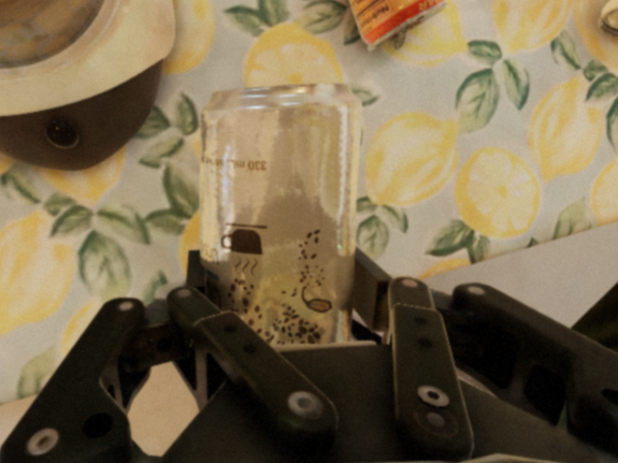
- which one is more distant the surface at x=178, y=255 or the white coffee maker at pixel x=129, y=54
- The surface at x=178, y=255.
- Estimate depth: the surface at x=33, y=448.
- Roughly 5.5 cm.
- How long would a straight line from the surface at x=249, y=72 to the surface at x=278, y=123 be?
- Roughly 18.8 cm.
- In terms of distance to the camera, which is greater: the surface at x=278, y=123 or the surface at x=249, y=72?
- The surface at x=249, y=72.
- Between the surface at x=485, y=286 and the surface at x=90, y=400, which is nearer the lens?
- The surface at x=90, y=400.
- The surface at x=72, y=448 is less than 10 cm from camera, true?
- Yes.
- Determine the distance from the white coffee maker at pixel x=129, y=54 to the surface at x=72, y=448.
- Roughly 21.6 cm.
